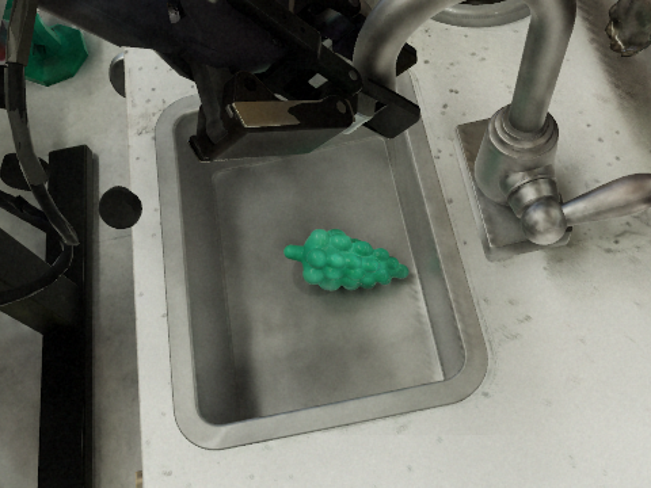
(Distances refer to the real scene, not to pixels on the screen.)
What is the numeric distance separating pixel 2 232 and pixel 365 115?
2.369 ft

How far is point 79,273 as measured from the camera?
1066mm

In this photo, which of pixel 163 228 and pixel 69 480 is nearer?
pixel 163 228

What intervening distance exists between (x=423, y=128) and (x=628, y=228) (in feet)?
0.473

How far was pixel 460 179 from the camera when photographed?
1.447 feet

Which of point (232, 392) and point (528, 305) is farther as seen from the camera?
point (232, 392)

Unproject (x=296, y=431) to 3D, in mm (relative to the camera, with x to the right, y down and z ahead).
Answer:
(-17, 107, 387)

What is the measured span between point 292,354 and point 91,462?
619 millimetres

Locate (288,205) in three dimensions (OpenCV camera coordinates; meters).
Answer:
(-0.029, -0.030, 0.527)

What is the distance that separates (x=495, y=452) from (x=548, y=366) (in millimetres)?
57

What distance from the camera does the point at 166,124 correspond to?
19.30 inches

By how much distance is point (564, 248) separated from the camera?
411mm

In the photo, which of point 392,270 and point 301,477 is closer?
point 301,477

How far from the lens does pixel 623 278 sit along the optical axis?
1.308 feet

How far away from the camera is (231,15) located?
0.247 m

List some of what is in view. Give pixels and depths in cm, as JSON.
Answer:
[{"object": "tap lever", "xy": [600, 201], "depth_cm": 36.1}, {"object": "faucet", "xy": [537, 65], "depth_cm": 31.4}, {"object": "green toy", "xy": [342, 265], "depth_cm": 46.1}]

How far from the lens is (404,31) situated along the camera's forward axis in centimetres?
27.3

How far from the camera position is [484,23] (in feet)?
1.596
